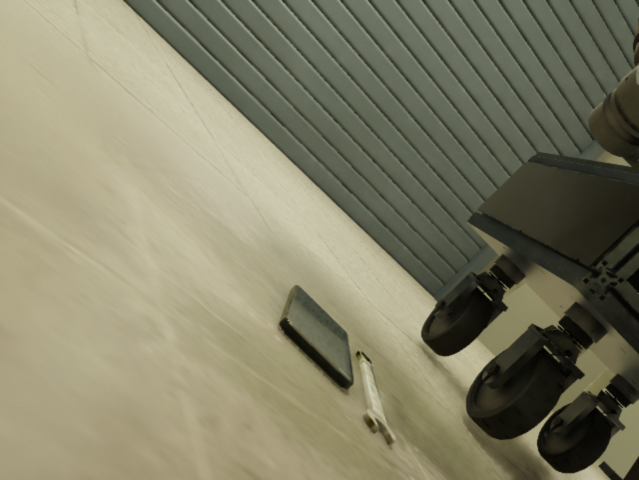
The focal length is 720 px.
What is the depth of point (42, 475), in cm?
21.3
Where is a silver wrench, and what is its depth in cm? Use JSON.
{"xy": [371, 393], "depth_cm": 62.9}
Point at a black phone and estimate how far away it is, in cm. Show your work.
Position in the image: (321, 349)
Endpoints: (285, 303), (352, 369)
Apparent size = sqrt((352 - 285)^2 + (369 - 303)^2) = 94 px
Physical size ≈ 8.2 cm
Distance from the camera = focal length * physical size / apparent size = 720 * 8.2 / 94 = 62.8 cm
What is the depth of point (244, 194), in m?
1.035
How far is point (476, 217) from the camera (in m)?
1.328
